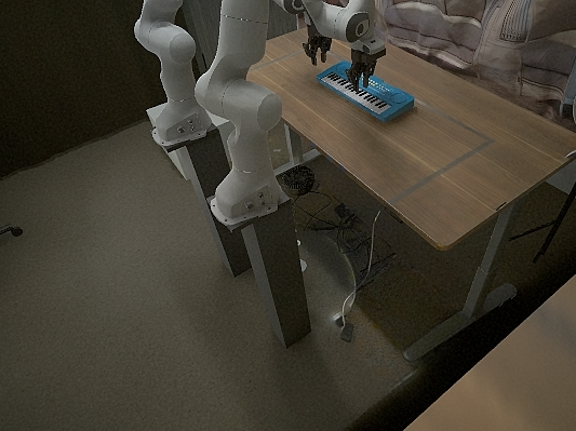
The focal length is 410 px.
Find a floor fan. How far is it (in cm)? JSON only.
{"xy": [303, 182], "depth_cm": 257.0}
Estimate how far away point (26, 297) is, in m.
2.15
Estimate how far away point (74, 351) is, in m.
1.92
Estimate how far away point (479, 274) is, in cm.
168.5
